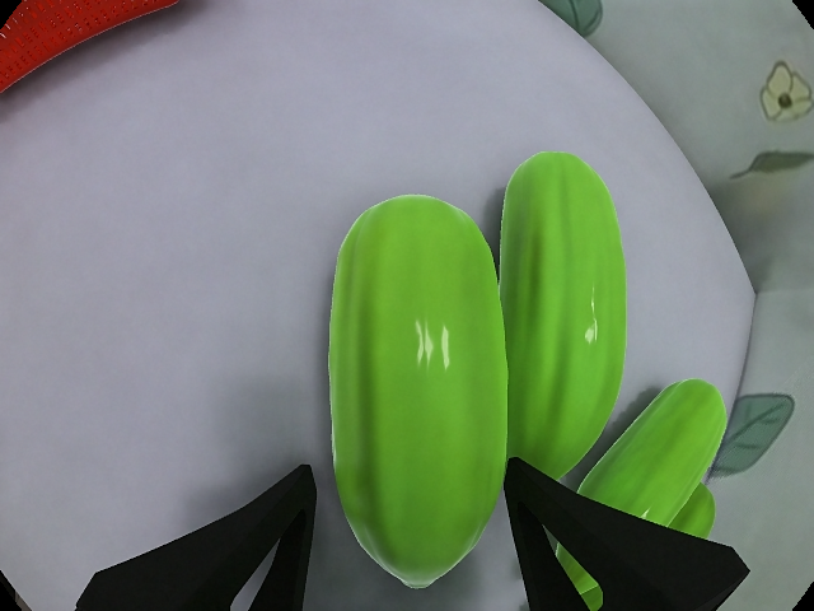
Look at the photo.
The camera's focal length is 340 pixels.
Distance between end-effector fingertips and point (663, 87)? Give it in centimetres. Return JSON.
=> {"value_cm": 37.4}
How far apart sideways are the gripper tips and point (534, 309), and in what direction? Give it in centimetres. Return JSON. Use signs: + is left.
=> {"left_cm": -3.9}
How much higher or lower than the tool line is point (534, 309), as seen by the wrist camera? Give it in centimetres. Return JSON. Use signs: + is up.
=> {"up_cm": 5.2}
